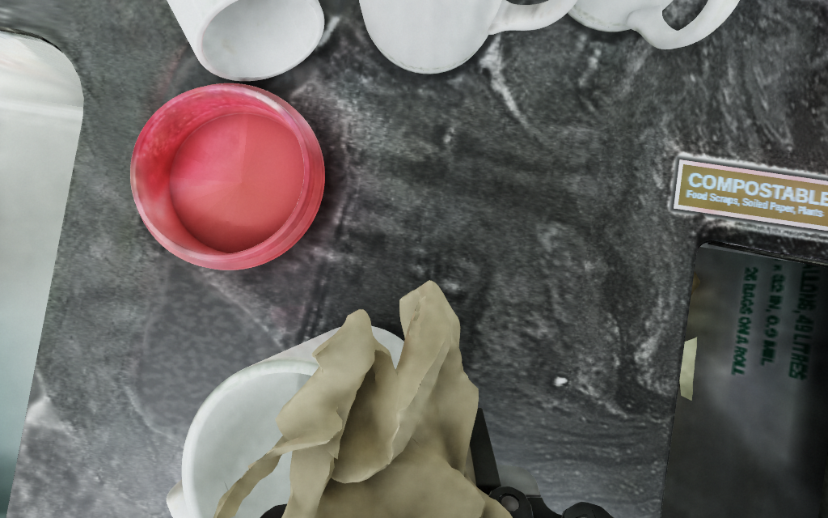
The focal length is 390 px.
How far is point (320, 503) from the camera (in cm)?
8.5
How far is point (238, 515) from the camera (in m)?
0.147
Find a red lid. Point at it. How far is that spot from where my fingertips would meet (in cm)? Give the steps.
Where the fingertips would meet: pixel (429, 429), depth ≈ 15.1 cm
Red lid: pixel (246, 197), depth ≈ 22.0 cm
Ahead = object depth - fingertip depth = 22.0 - 15.1 = 6.9 cm
Right of the fingertips ≈ -10.0 cm
Down from the fingertips ≈ -10.1 cm
Total distance = √(ahead² + right² + down²) = √(6.9² + (-10.0)² + (-10.1)²) = 15.8 cm
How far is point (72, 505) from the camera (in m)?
0.221
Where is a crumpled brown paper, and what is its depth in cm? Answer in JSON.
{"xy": [393, 440], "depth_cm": 7.9}
